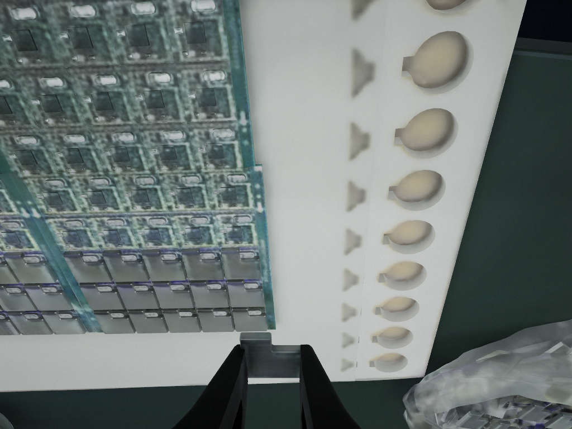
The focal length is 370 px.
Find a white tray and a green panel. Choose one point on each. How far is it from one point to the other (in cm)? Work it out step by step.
White tray: pixel (409, 205), depth ≈ 17.8 cm
Green panel: pixel (157, 222), depth ≈ 17.1 cm
Gap across the image ≈ 11.8 cm
Depth gap = 17.8 - 17.1 = 0.7 cm
Straight-line distance = √(gap across the image² + depth gap²) = √(11.8² + 0.7²) = 11.8 cm
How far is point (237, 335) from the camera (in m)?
0.230
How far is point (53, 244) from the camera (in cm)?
18.2
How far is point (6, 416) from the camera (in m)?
0.324
